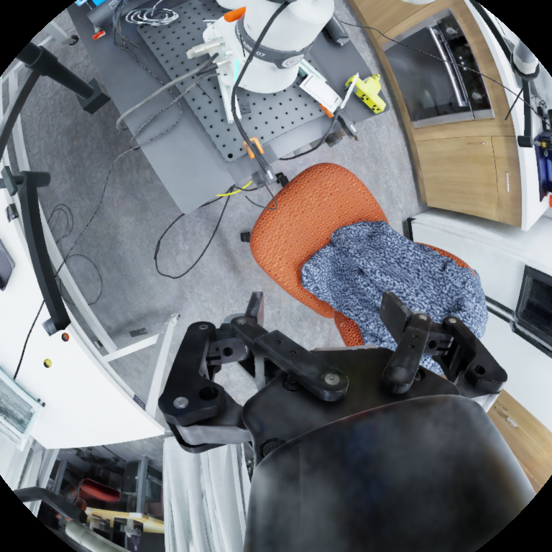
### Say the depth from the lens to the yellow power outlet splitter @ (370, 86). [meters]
0.401m

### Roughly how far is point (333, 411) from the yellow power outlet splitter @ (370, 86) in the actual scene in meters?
0.636m

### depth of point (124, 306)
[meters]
1.230m

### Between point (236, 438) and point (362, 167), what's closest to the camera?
point (236, 438)

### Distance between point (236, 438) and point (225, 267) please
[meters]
1.266m

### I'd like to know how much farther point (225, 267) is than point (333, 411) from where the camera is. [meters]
1.235m

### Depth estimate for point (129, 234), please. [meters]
1.104m

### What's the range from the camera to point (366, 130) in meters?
1.186m

